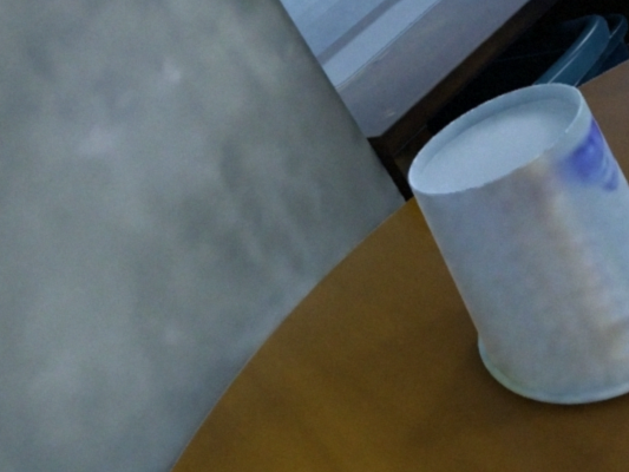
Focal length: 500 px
The white cup at pixel (559,200) or the spot at (404,418), farther from camera?
spot at (404,418)
Looking at this photo, is the spot at (388,327) farther from the camera than the spot at (351,292)? Reply YES or NO.
NO.
Please estimate how far the white cup at pixel (559,200) lies from the spot at (388,327). Give it in cm.
12.0
Next, the distance between the spot at (404,418) and the spot at (46,181). Give it in cm.
18.7
How far away from the viewer does the spot at (46,181) sit? Give it in cm.
23.3
How far apart, point to point, are the spot at (13,288) and the spot at (23,58)? Give it in cm.
10.1
Can you tell how far the spot at (23,58) is from the camera? Give it in cm.
22.4
